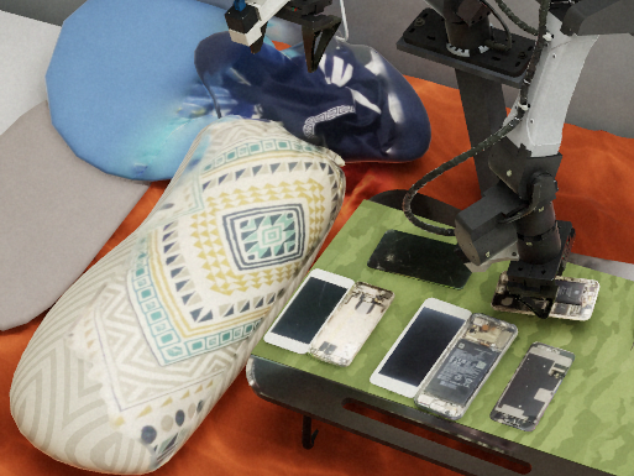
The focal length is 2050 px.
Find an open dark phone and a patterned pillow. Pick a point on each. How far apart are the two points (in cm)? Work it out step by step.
Open dark phone: pixel (455, 392), depth ≈ 266.4 cm
Patterned pillow: pixel (103, 395), depth ≈ 285.3 cm
Offset across the image ≈ 49.2 cm
Depth offset = 285.3 - 266.4 = 18.9 cm
Total distance = √(offset across the image² + depth offset²) = √(49.2² + 18.9²) = 52.7 cm
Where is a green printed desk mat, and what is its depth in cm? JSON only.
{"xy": [608, 420], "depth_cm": 260.9}
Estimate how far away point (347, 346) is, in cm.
275.6
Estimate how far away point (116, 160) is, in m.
3.30
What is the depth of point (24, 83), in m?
3.72
